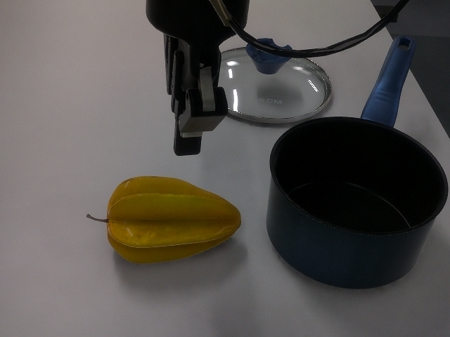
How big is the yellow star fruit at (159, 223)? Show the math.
Actual size ≈ 9.8 cm
Opposite edges: (124, 258), (199, 187)
Size in the image = √((199 - 124)² + (258 - 187)²) = 103 px
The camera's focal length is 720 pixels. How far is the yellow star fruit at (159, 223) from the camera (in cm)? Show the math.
Depth = focal length × actual size / size in the image = 720 × 9.8 / 103 = 68.5 cm
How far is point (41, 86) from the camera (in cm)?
89.3
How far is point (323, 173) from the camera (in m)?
0.794
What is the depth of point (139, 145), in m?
0.822
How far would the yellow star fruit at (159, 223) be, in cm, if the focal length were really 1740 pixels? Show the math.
Depth = focal length × actual size / size in the image = 1740 × 9.8 / 103 = 165.6 cm
